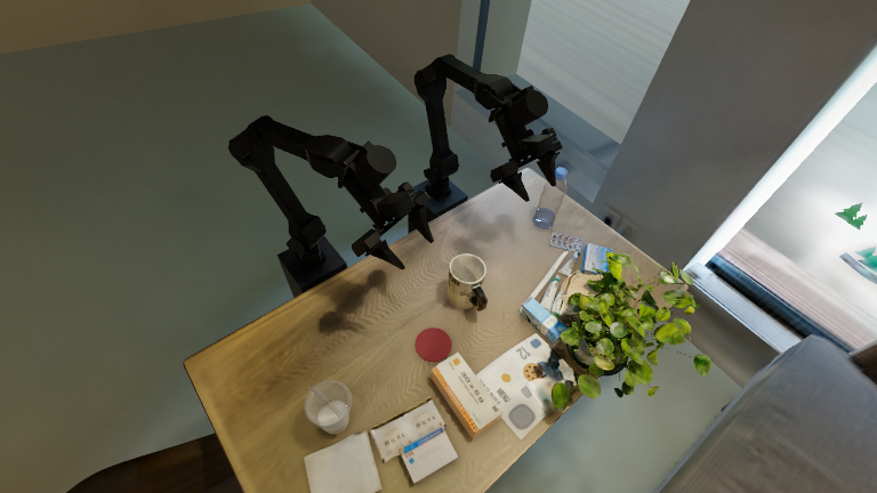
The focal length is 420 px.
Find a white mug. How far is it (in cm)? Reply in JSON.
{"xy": [468, 266], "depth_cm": 108.1}
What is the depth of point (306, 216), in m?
1.04
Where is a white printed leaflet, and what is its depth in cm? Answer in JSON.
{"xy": [531, 357], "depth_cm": 101.9}
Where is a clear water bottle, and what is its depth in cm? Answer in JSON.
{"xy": [550, 208], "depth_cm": 121.1}
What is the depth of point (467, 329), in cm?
106.1
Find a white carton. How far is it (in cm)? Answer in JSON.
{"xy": [460, 379], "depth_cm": 92.3}
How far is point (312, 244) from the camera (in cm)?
105.7
